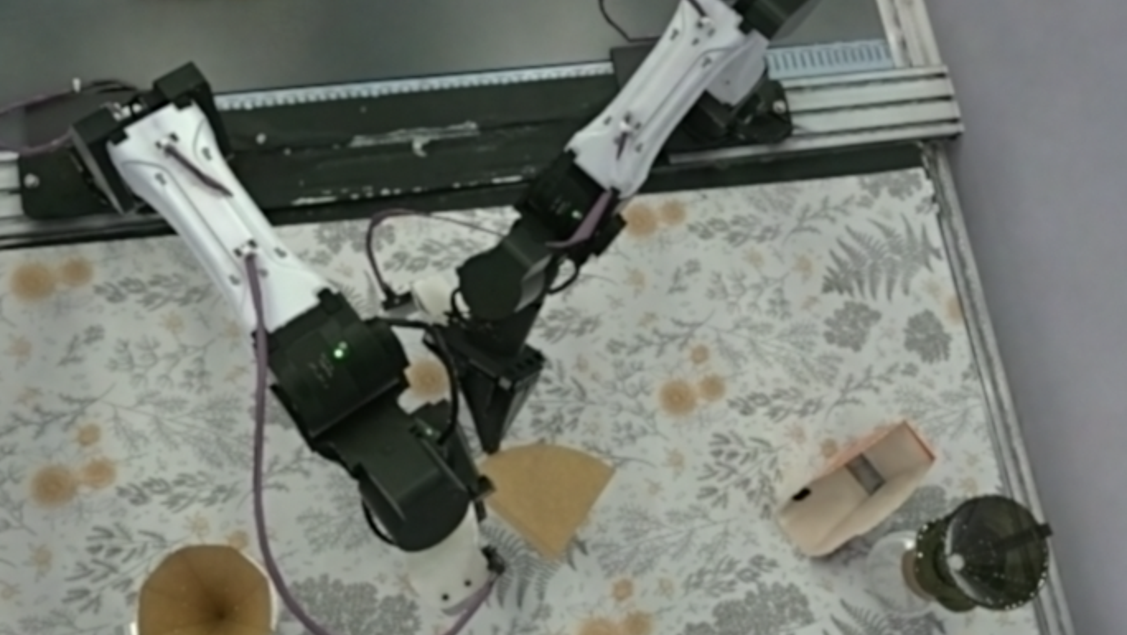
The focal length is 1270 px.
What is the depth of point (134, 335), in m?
1.246
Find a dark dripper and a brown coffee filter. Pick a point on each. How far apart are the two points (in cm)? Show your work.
Dark dripper: at (986, 535), depth ≈ 120.2 cm
Brown coffee filter: at (211, 594), depth ≈ 104.2 cm
Gap across the image ≈ 68.0 cm
Depth gap = 120.2 - 104.2 = 16.0 cm
Total distance = sqrt(gap across the image^2 + depth gap^2) = sqrt(68.0^2 + 16.0^2) = 69.9 cm
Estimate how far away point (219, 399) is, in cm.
124.7
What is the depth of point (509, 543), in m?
1.269
